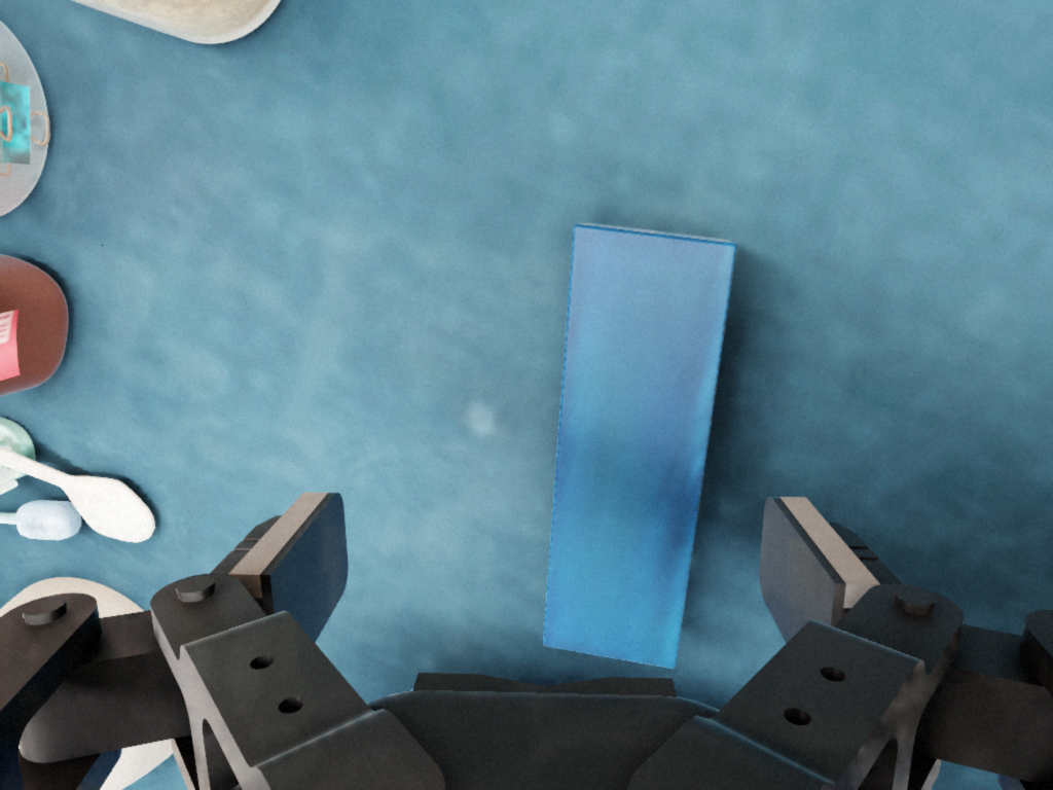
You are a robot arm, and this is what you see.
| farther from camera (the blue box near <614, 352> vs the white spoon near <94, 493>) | The white spoon |
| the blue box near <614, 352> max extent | 16 centimetres |
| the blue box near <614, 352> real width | 5 centimetres |
